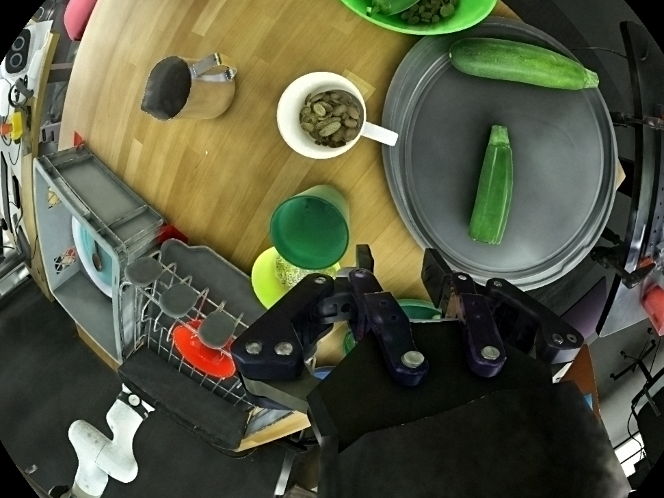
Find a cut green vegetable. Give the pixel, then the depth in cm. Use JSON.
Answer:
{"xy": [495, 206], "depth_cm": 23.6}

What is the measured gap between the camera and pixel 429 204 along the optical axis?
0.289 metres

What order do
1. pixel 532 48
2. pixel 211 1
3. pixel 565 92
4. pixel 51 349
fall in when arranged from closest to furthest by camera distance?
pixel 532 48, pixel 565 92, pixel 211 1, pixel 51 349

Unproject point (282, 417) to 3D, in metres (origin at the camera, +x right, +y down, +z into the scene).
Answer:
(-0.079, 0.268, 0.357)

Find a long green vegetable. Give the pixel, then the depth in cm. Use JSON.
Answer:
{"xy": [463, 53], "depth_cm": 17.8}

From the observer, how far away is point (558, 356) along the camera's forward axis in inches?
2.68

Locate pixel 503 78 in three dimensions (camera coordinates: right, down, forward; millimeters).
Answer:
(170, -171, 186)

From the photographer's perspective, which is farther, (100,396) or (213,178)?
(100,396)

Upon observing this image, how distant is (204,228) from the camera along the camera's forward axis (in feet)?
1.181

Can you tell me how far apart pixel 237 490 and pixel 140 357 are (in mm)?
905

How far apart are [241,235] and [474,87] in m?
0.346

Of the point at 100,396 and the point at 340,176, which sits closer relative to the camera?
the point at 340,176

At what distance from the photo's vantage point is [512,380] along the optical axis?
0.200 feet

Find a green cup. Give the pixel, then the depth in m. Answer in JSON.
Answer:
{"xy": [307, 235], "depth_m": 0.303}

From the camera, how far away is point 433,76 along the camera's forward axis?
0.223 m

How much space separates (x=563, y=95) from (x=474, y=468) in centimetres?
37.1

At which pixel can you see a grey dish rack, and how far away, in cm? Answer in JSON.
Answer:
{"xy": [137, 279], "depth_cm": 25.6}

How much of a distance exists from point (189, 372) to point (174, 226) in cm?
35.2

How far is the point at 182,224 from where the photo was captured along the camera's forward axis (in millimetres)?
364

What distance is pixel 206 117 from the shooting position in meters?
0.258

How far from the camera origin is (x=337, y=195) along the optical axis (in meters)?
0.270
